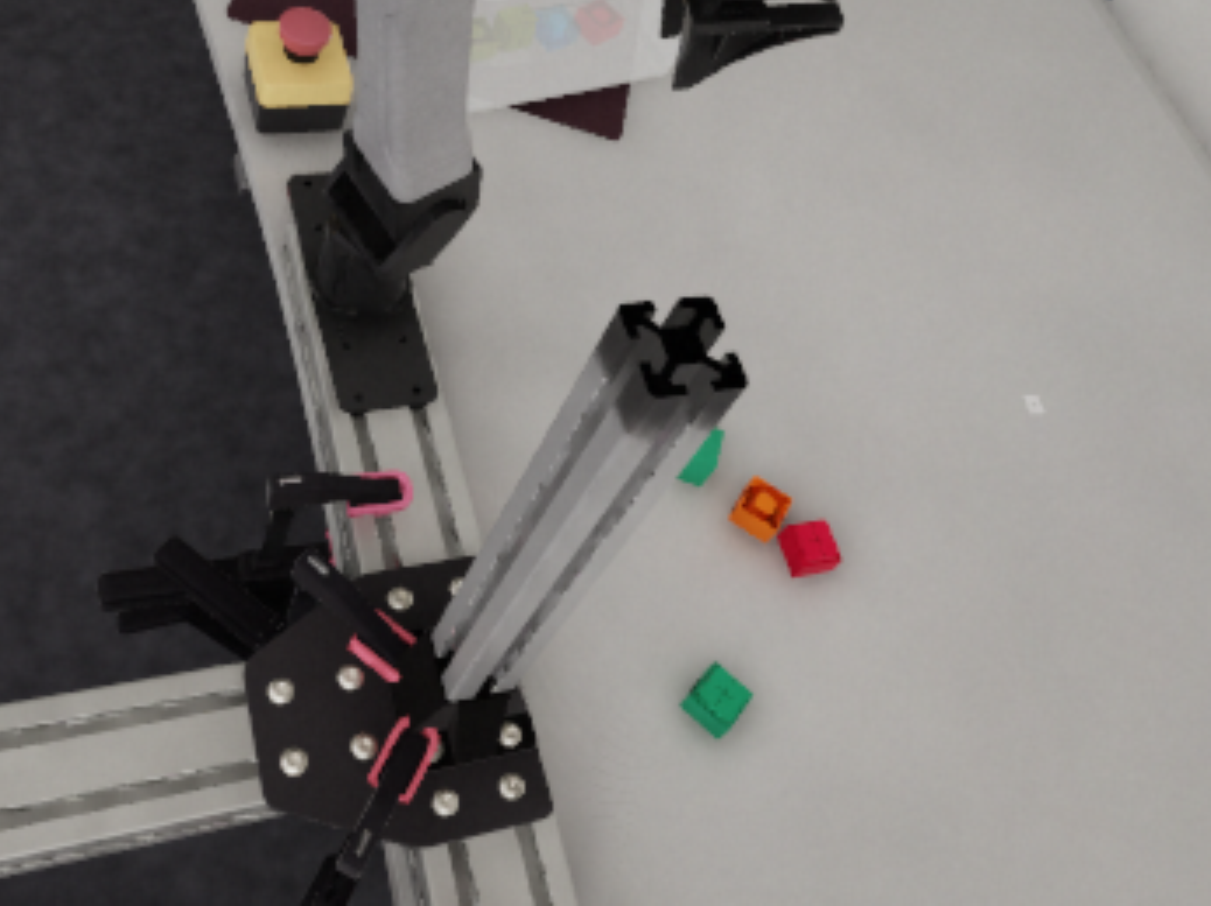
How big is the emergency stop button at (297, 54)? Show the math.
True size: about 9.8 cm
Edges: (297, 7), (297, 132)
Size in the image = 132 - 7 = 125 px
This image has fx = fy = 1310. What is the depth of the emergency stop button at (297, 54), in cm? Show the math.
Depth = focal length * true size / size in the image = 1310 * 9.8 / 125 = 102.7 cm
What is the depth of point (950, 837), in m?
0.844
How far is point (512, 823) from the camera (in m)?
0.735
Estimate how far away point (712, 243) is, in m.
1.089
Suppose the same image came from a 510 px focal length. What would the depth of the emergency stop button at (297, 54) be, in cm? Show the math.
Depth = focal length * true size / size in the image = 510 * 9.8 / 125 = 40.0 cm
